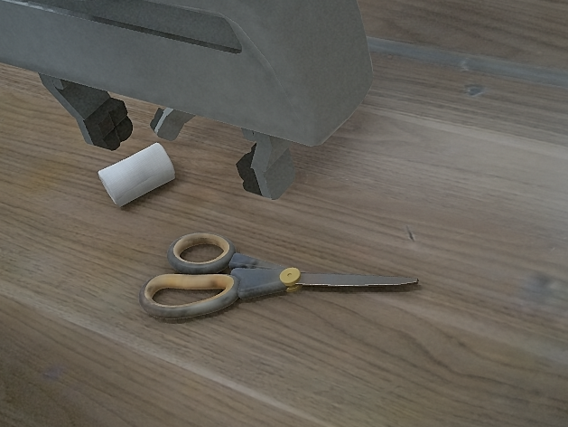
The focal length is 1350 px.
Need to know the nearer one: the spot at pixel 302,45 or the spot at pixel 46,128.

the spot at pixel 302,45

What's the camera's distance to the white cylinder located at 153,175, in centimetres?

106 cm

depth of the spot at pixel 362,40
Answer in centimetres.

49 cm

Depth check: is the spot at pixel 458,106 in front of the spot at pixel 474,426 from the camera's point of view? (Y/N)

N

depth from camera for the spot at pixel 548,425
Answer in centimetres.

81 cm

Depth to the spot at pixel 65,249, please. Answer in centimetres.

104 cm

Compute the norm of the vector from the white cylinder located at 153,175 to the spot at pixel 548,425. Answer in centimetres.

40 cm

